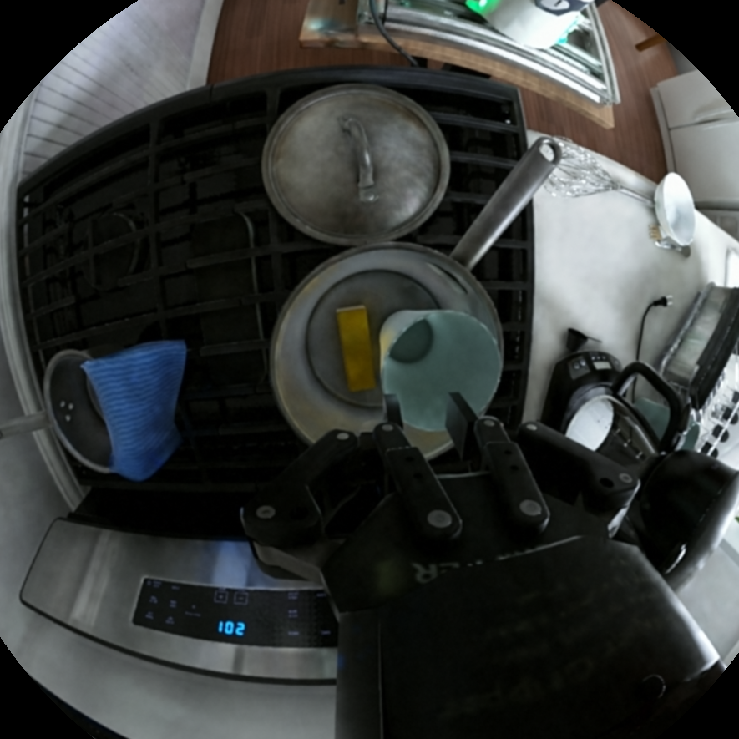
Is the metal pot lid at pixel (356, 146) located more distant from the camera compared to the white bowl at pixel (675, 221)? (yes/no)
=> no
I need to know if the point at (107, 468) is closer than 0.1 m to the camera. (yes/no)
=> no
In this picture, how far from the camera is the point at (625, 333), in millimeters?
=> 405 mm
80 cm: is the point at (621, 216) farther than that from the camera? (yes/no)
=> no
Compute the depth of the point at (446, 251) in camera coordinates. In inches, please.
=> 14.8 in
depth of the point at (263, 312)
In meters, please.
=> 0.375 m
